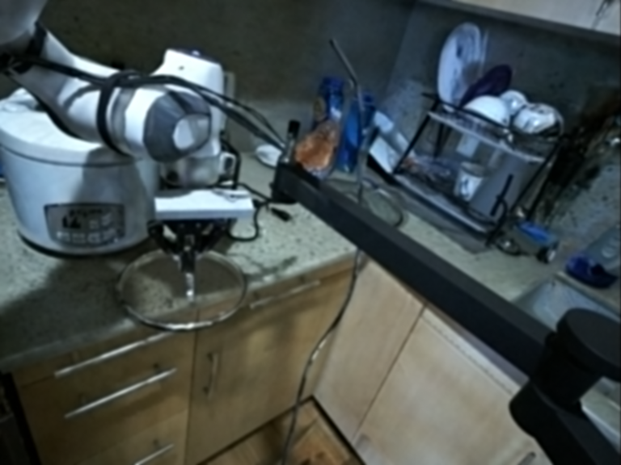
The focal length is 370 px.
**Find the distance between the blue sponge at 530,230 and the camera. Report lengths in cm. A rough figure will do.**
110

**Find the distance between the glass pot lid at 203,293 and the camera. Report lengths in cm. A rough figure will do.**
65

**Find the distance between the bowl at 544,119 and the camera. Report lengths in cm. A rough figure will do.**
101

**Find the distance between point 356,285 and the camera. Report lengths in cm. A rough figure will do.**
113

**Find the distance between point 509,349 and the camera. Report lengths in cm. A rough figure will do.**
21

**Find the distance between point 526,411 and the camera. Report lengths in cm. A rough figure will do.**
20

